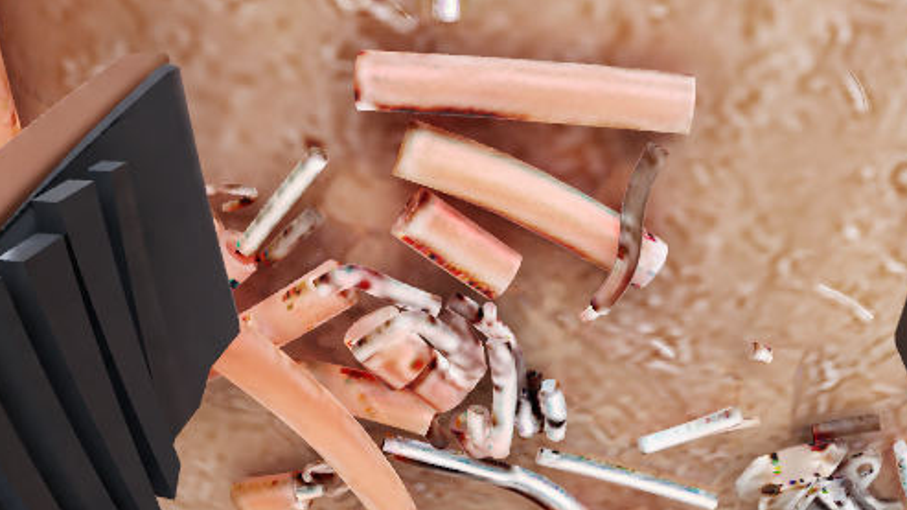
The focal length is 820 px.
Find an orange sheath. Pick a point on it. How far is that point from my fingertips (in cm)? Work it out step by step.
Where the fingertips would meet: at (577, 214), depth ≈ 6.6 cm
Orange sheath: at (635, 100), depth ≈ 10.1 cm
Forward = object depth - fingertip depth = 10.1 - 6.6 = 3.5 cm
Right of the fingertips ≈ 1.0 cm
Down from the fingertips ≈ -1.3 cm
Distance = √(forward² + right² + down²) = √(3.5² + 1.0² + (-1.3)²) = 3.9 cm
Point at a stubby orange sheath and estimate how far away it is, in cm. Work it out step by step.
Position in the image: (457, 240)
Opposite edges: (403, 208), (510, 281)
Size in pixels = √((510 - 403)² + (281 - 208)²) = 130 px
Real size ≈ 1.9 cm
Depth = focal length · real size / size in pixels = 820 · 1.9 / 130 = 12.0 cm
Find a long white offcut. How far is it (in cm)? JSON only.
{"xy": [670, 492], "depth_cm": 14.5}
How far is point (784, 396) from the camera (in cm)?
13.6
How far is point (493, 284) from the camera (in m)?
0.116
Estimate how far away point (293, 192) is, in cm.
11.4
